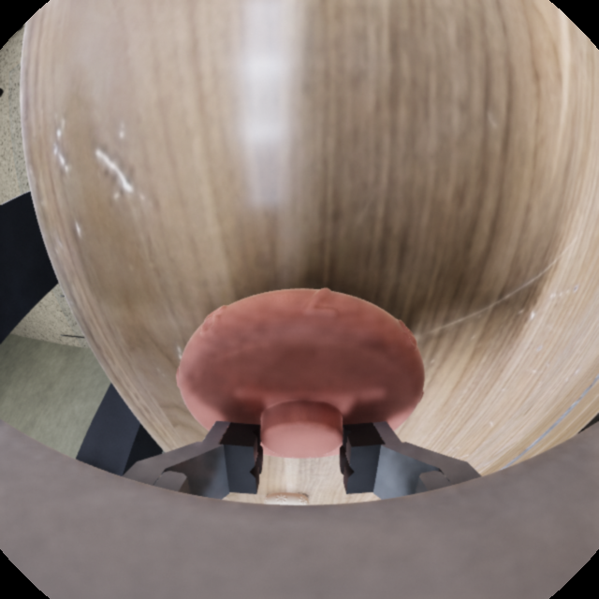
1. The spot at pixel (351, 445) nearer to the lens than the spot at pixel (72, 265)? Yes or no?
yes
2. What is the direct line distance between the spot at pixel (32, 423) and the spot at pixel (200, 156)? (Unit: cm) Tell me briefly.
Looks like 180.4 cm.
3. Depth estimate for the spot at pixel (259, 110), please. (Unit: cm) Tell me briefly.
Approximately 6.2 cm.
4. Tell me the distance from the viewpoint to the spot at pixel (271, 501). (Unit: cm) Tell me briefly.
Approximately 23.7 cm.
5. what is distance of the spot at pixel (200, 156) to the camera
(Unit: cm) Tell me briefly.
It's roughly 6.8 cm from the lens.
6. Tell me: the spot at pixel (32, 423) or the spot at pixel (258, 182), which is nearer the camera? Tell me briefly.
Closer: the spot at pixel (258, 182)
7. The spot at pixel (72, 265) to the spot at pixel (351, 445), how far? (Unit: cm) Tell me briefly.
Looks like 12.7 cm.
